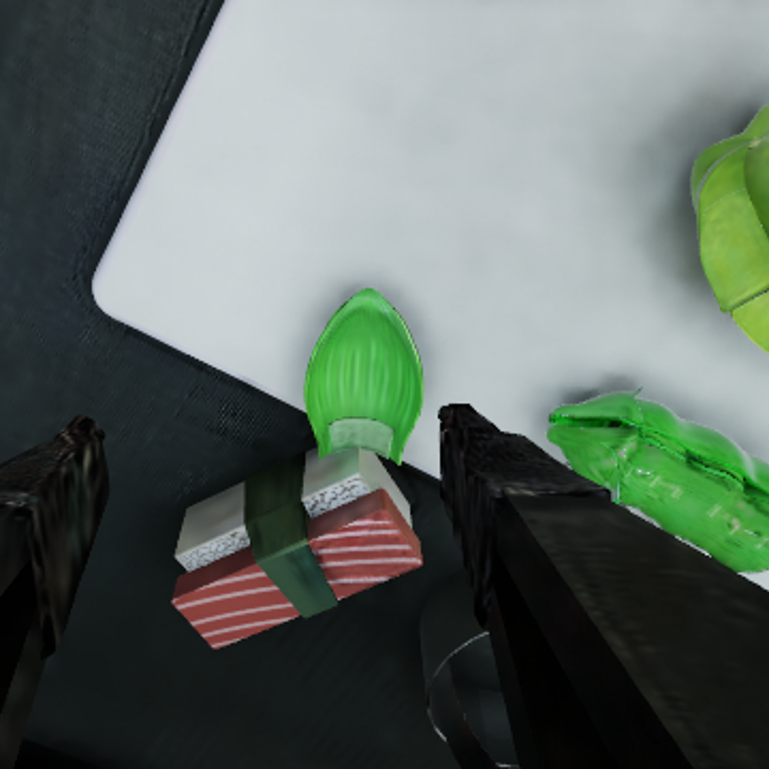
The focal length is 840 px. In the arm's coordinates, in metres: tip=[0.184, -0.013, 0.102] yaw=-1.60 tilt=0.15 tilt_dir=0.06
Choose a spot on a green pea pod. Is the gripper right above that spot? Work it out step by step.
Green pea pod: at (616, 415)
Spot straight below the gripper: (305, 194)
Offset right in the image ≈ 0.086 m
Offset up in the image ≈ -0.056 m
Image right, in the arm's axes = (cos(yaw), sin(yaw)) = (cos(-1.60), sin(-1.60)) = (-0.029, -1.000)
Image up, in the arm's axes = (-sin(yaw), cos(yaw)) = (1.000, -0.029)
Move = offset right × image right + offset up × image up = 0.086 × (-0.029, -1.000) + (-0.056) × (1.000, -0.029) = (-0.058, -0.084) m
Goal = tip + move = (0.184, -0.013) + (-0.058, -0.084) = (0.126, -0.097) m
Distance to move = √((-0.058)² + (-0.084)²) = 0.102 m
Lined up (within 0.02 m)? 0.102 ≥ 0.02, so no
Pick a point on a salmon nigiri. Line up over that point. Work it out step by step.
Salmon nigiri: at (349, 524)
Spot straight below the gripper: (305, 194)
Offset right in the image ≈ 0.013 m
Offset up in the image ≈ -0.088 m
Image right, in the arm's axes = (cos(yaw), sin(yaw)) = (cos(-1.60), sin(-1.60)) = (-0.029, -1.000)
Image up, in the arm's axes = (-sin(yaw), cos(yaw)) = (1.000, -0.029)
Move = offset right × image right + offset up × image up = 0.013 × (-0.029, -1.000) + (-0.088) × (1.000, -0.029) = (-0.088, -0.010) m
Goal = tip + move = (0.184, -0.013) + (-0.088, -0.010) = (0.096, -0.023) m
Distance to move = √((-0.088)² + (-0.010)²) = 0.089 m
Lined up before moving (within 0.02 m)? 0.089 ≥ 0.02, so no
